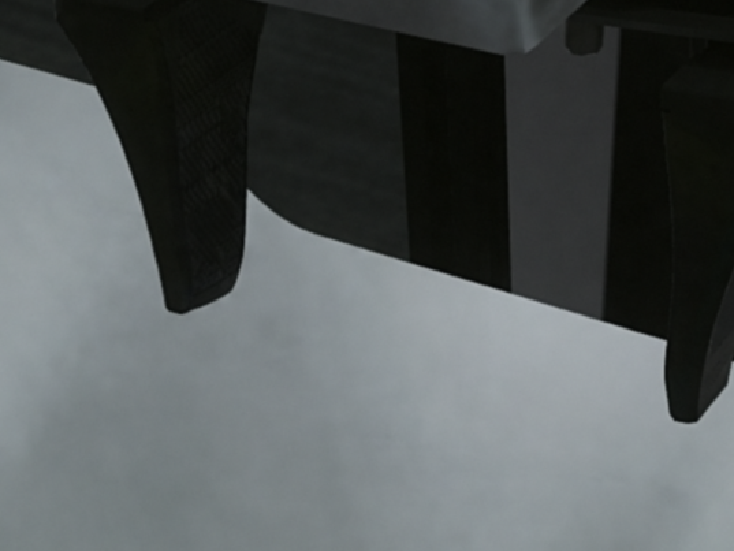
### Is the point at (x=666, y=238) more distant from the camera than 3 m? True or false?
False.

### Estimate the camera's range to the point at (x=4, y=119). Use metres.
0.99 m.

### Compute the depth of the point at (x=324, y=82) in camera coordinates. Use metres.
1.99 m.

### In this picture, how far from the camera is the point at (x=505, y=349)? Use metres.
0.94 m.

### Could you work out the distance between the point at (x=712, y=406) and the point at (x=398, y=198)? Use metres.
1.02 m.

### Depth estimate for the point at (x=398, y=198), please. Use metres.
1.94 m.

